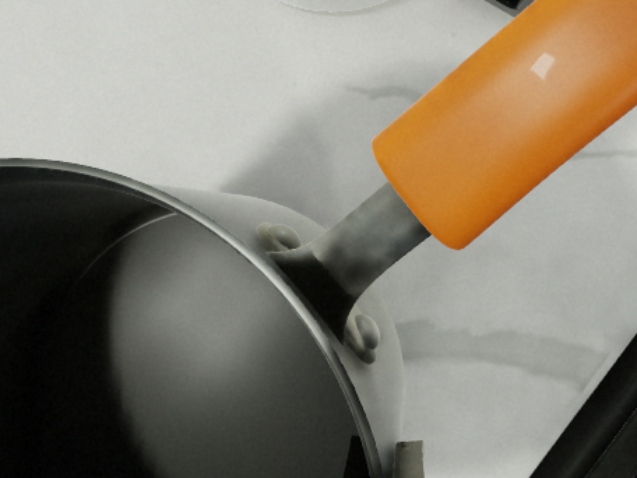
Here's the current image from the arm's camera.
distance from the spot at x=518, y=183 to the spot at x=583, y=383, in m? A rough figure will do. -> 0.22 metres
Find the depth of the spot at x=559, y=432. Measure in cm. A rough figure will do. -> 31 centimetres
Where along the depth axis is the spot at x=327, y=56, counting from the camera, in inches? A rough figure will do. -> 12 inches
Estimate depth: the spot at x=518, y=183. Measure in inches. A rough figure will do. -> 4 inches
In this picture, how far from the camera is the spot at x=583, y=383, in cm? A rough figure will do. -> 30 centimetres
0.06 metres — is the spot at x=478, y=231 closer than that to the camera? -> no
